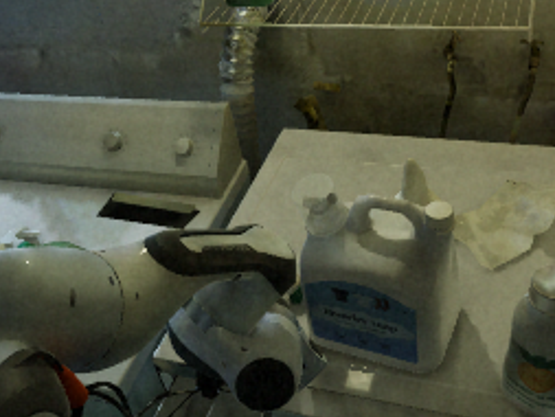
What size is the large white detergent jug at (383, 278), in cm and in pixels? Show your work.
Physical size ≈ 25.5 cm
Opposite edges: (300, 256), (460, 300)
Apparent size = sqrt((460 - 300)^2 + (300 - 256)^2) = 166 px
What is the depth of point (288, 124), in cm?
195.9
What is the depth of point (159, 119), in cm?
158.4
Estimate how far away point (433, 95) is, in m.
1.761
